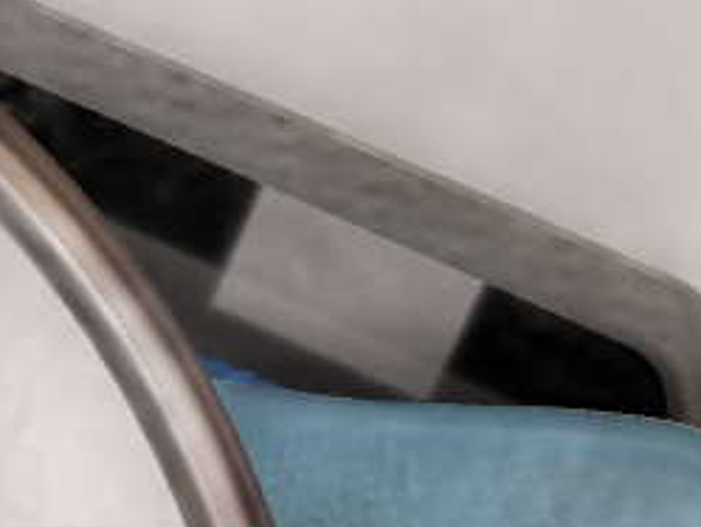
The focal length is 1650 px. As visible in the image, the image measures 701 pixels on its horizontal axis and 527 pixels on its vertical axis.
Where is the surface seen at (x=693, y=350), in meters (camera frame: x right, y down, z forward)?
(0.035, 0.009, 0.173)

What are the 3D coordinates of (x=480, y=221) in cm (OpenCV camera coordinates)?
(1.3, -0.4, 17.4)

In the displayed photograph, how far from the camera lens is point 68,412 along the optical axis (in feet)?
0.360

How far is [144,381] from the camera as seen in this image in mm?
79

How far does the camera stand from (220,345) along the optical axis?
17.6cm

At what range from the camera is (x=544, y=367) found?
0.174m

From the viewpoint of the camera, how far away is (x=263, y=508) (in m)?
0.079

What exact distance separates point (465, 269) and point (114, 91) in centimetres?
4.2

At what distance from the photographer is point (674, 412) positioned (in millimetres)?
173

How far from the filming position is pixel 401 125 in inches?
7.00

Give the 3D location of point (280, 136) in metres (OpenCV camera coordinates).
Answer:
(-0.007, -0.013, 0.174)

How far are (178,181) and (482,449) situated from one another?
0.140ft

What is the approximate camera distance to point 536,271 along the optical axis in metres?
0.173

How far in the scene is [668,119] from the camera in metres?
0.176
